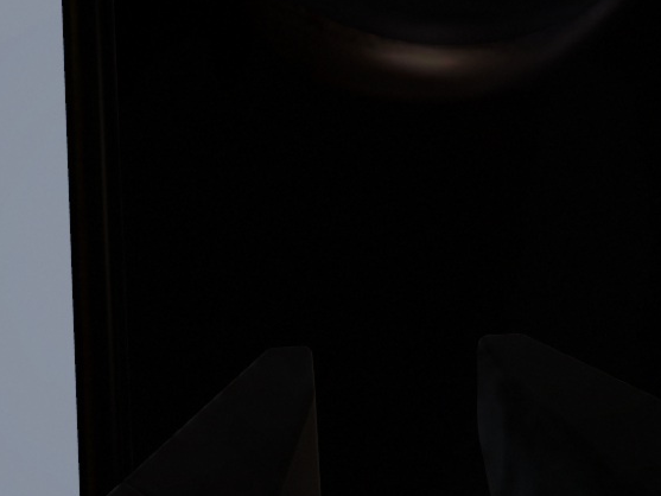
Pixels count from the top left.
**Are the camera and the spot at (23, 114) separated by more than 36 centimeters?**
no

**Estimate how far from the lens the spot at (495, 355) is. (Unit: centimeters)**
Maybe 10.2 centimeters.

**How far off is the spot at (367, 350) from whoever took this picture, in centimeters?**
Maybe 19.4 centimeters.

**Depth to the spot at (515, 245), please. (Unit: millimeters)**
Roughly 203 millimeters from the viewpoint.

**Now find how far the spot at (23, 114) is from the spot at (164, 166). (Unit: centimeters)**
I get 3.6 centimeters.

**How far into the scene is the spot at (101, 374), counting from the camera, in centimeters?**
About 16.2 centimeters.

